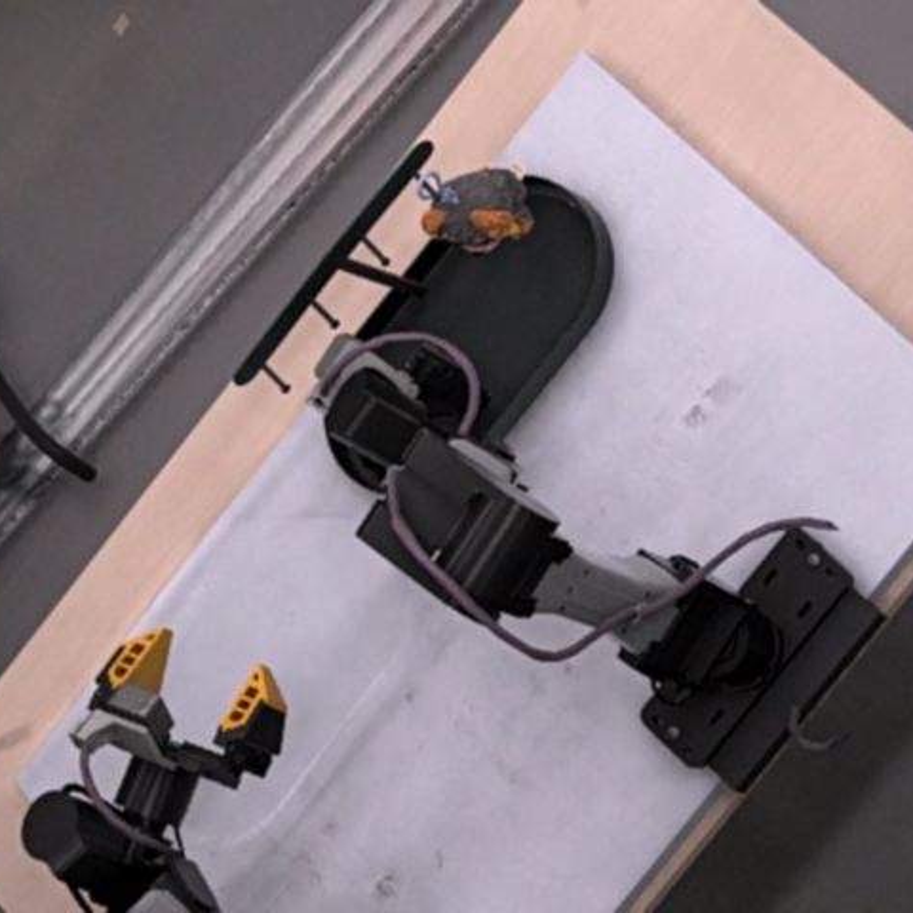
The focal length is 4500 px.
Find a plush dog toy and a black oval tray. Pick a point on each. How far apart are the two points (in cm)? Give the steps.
Plush dog toy: at (491, 204), depth ~ 355.3 cm
Black oval tray: at (499, 305), depth ~ 367.8 cm
Gap in the image plane ~ 7.6 cm
Depth gap = 367.8 - 355.3 = 12.5 cm
Total distance = sqrt(gap in the image plane**2 + depth gap**2) = sqrt(7.6**2 + 12.5**2) = 14.6 cm
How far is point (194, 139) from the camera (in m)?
4.621
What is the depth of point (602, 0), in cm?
371.0
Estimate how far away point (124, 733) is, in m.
3.489
